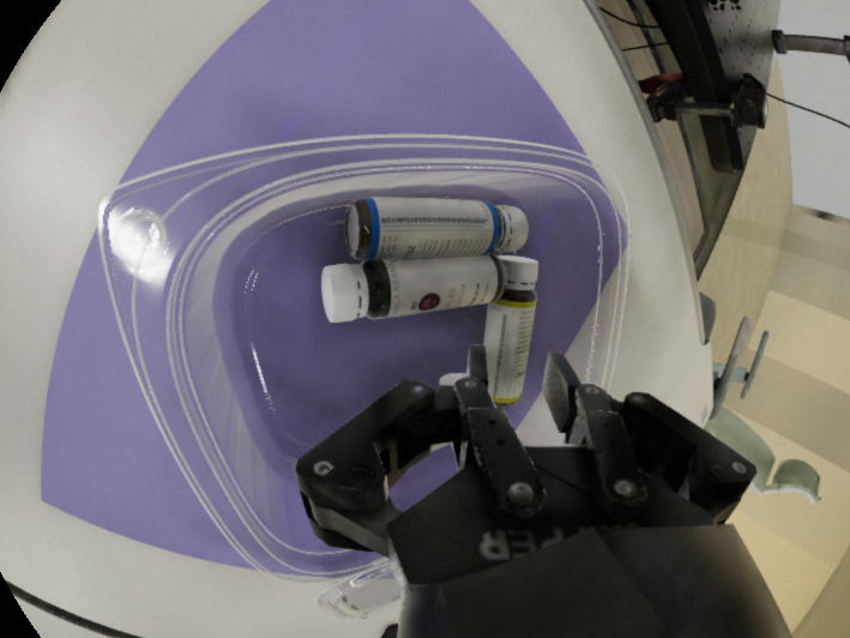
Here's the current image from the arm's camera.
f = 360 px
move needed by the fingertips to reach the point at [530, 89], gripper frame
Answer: Right: 11 mm; up: 142 mm; forward: 37 mm.
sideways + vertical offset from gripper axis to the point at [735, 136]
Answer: Right: 240 mm; up: 170 mm.
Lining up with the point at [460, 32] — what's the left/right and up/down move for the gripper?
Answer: Left: 25 mm; up: 163 mm.
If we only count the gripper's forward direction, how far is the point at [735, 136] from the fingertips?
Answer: About 136 mm.
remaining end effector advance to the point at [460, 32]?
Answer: About 13 mm.
